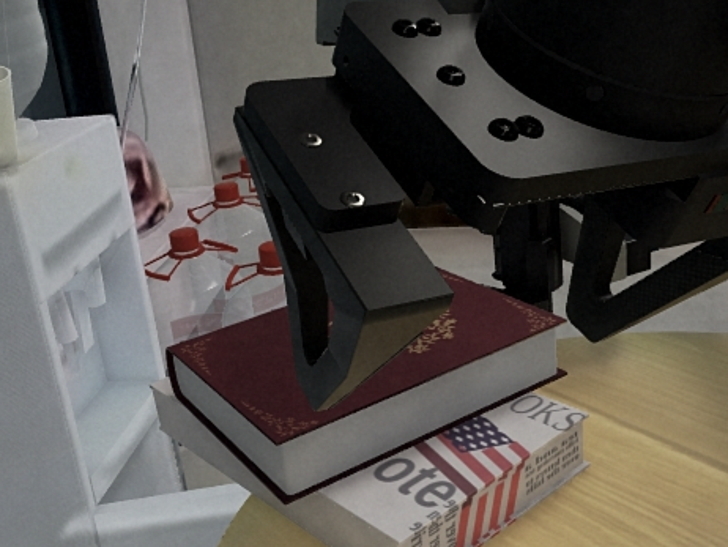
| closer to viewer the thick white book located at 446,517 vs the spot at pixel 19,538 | thick white book located at 446,517 |
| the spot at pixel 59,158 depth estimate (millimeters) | 1017 |
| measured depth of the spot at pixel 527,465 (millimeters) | 526 |
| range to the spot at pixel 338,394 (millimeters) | 218 |
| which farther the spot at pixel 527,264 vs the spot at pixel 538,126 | spot at pixel 527,264 |
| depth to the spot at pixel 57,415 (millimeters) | 1022 |
